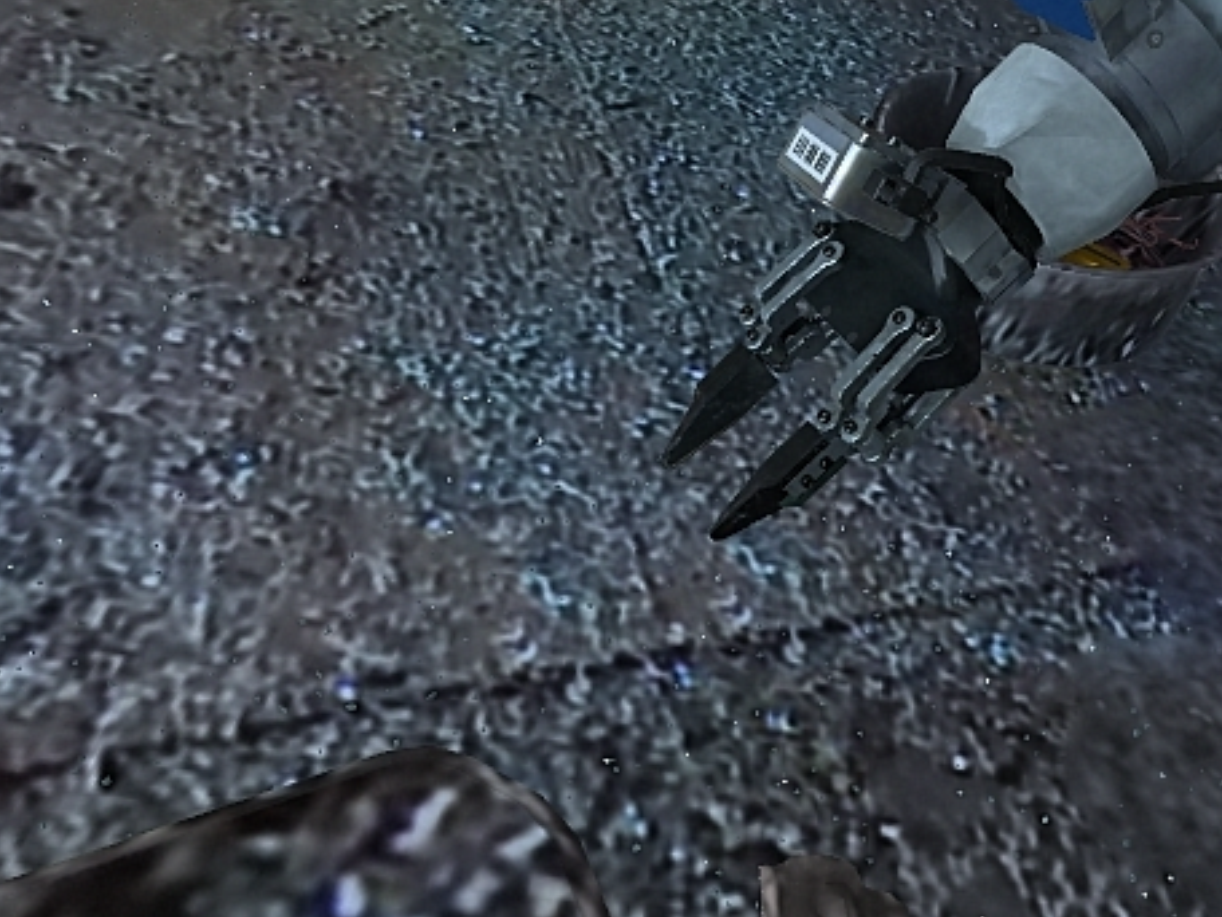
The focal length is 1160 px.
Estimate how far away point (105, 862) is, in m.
0.172
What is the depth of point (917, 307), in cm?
43.5
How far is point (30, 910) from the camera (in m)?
0.165
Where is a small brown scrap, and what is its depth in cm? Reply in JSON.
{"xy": [826, 915], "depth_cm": 44.1}
